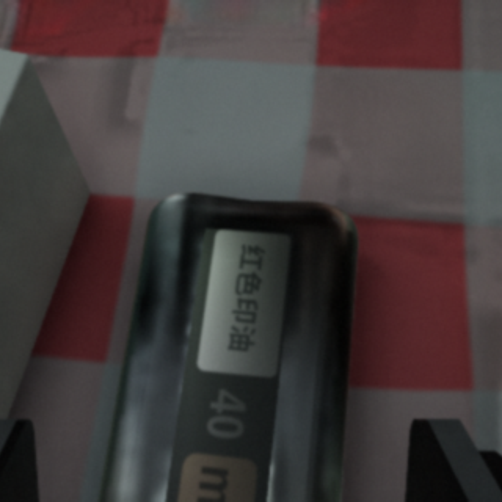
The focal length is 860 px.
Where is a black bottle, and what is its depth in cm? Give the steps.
Position in the image: (196, 347)
Opposite edges: (125, 345), (351, 360)
Size in the image = √((351 − 125)² + (360 − 345)²) = 226 px
Actual size ≈ 4.4 cm
Distance = focal length × actual size ÷ size in the image = 860 × 4.4 ÷ 226 = 16.7 cm
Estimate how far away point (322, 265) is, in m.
0.171
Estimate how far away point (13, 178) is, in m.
0.165
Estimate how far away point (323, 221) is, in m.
0.175
